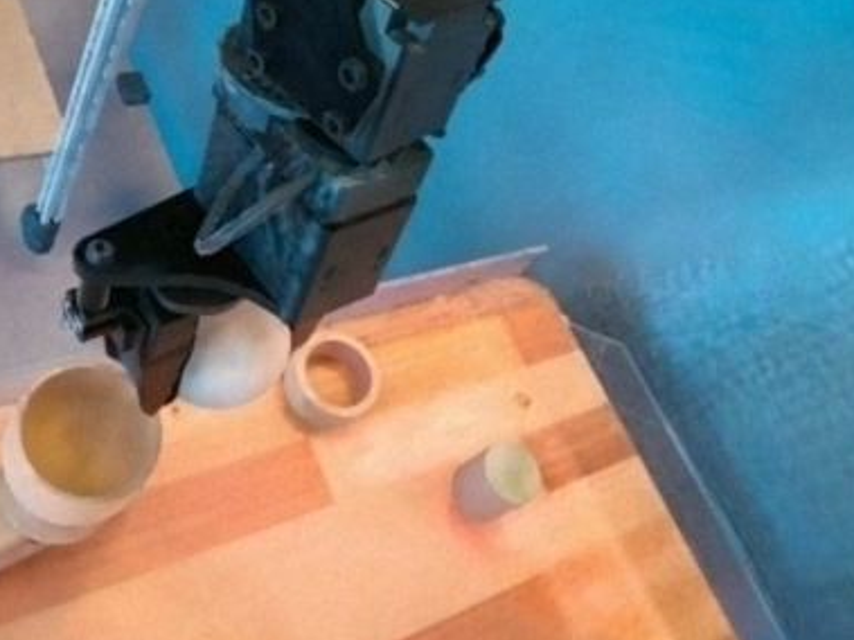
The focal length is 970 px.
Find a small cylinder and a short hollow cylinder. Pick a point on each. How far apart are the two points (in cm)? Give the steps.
Small cylinder: pixel (487, 492), depth ≈ 41.7 cm
Short hollow cylinder: pixel (368, 384), depth ≈ 43.6 cm
Offset in the image plane ≈ 6.6 cm
Depth offset = 43.6 - 41.7 = 1.9 cm
Distance = √(offset in the image plane² + depth offset²) = √(6.6² + 1.9²) = 6.9 cm
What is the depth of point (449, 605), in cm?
41.1
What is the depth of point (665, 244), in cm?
53.9
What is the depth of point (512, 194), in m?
0.63
